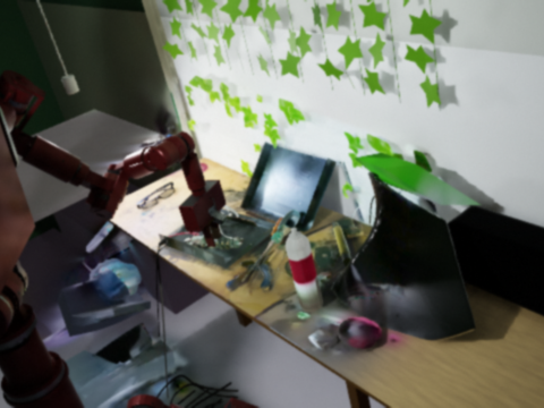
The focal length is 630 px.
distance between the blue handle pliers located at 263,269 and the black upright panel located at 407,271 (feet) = 1.3
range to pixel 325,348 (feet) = 4.3
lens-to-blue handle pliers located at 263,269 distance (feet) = 5.2
